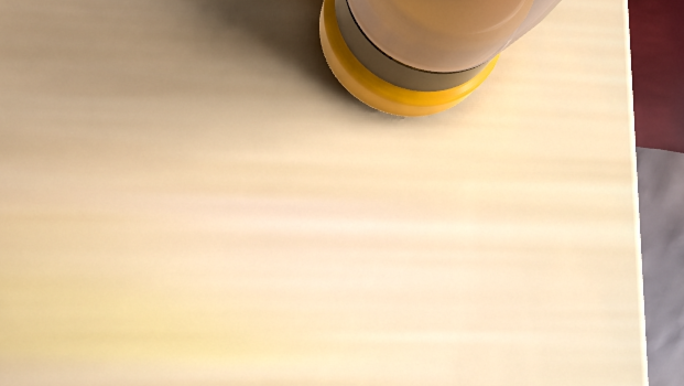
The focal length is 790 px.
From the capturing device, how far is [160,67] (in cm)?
21.2

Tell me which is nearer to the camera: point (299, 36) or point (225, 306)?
point (225, 306)

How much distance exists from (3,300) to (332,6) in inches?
4.44

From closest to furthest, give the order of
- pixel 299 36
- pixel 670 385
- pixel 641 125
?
pixel 299 36
pixel 670 385
pixel 641 125

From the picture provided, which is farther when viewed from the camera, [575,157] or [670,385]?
[670,385]

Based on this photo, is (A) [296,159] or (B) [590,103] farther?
(B) [590,103]

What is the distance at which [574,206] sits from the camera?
0.225 m

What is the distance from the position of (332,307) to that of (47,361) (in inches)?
2.83

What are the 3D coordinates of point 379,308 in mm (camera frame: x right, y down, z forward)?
(10, 30, 208)

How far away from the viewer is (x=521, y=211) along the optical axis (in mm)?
222

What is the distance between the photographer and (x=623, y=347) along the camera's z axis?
0.714ft

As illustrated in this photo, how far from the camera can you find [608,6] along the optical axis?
243mm

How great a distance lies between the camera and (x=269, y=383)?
0.649 feet

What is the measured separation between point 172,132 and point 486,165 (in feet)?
0.287

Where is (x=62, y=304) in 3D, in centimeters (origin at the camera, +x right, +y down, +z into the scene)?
(-7.0, 2.8, 19.3)

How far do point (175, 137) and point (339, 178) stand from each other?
0.149ft

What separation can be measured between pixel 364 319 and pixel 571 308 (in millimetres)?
58

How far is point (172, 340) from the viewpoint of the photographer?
0.196 m

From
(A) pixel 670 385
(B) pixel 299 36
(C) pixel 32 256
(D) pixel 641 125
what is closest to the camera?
(C) pixel 32 256

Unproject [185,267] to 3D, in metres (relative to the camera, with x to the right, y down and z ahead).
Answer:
(-0.040, 0.019, 0.201)

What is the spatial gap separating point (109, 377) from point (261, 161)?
0.222ft

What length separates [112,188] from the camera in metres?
0.202

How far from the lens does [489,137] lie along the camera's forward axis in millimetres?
225
